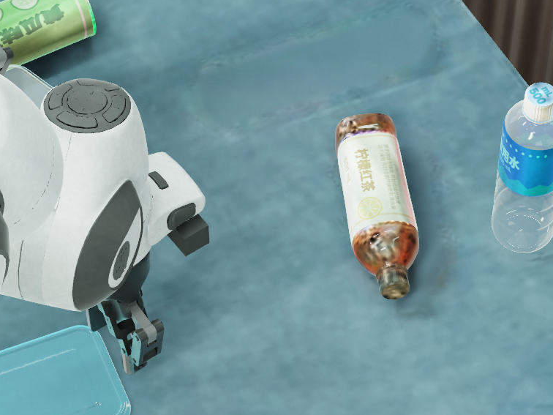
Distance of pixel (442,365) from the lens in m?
2.03 metres
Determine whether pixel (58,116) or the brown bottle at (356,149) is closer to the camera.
pixel (58,116)
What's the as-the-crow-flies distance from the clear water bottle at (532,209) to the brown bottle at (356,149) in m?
0.18 metres
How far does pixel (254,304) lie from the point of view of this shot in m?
2.07 metres
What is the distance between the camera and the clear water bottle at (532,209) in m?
2.04 metres
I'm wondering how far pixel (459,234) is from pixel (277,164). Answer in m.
0.20 metres
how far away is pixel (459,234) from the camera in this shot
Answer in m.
2.12 metres
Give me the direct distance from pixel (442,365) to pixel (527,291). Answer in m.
0.12 metres
